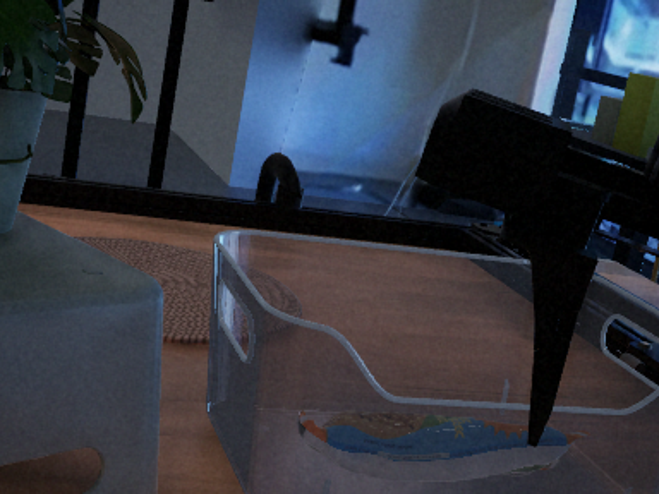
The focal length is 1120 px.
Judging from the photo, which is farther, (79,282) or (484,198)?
(79,282)

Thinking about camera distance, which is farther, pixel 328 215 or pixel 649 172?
pixel 328 215

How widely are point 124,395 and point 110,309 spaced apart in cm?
3.3

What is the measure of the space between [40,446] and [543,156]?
0.623 ft

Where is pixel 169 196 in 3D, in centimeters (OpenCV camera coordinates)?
(-12.5, -4.0, 87.6)

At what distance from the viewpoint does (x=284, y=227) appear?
910 mm

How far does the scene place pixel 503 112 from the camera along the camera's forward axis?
1.064 ft

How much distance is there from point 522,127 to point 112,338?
16.0 centimetres

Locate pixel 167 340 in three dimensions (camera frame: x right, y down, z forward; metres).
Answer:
(-0.086, 0.050, 0.597)

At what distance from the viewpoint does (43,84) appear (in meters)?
0.35

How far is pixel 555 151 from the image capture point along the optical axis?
1.045ft

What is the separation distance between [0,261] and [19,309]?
44mm

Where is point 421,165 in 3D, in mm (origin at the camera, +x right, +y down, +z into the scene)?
(27, -24, 328)

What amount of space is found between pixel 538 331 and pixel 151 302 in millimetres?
138

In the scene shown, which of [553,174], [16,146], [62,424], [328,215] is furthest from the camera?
[328,215]

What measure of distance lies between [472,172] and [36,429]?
6.59 inches

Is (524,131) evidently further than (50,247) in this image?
No

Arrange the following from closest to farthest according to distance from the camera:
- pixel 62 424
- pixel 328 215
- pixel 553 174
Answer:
1. pixel 553 174
2. pixel 62 424
3. pixel 328 215

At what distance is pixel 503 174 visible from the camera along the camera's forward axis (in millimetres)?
320

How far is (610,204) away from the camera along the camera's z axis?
34.1cm

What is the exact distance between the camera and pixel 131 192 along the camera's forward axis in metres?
0.87

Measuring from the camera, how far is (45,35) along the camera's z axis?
1.168 feet

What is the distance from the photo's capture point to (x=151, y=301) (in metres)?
0.40
